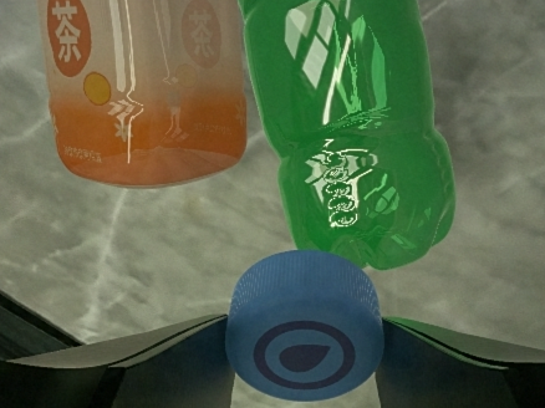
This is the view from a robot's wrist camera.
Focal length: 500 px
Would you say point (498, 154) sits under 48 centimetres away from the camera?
yes

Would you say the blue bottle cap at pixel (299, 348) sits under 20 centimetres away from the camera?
yes

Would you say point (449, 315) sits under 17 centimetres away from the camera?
no

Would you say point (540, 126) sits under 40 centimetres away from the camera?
yes

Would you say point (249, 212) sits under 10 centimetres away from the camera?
no

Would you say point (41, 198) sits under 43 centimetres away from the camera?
yes

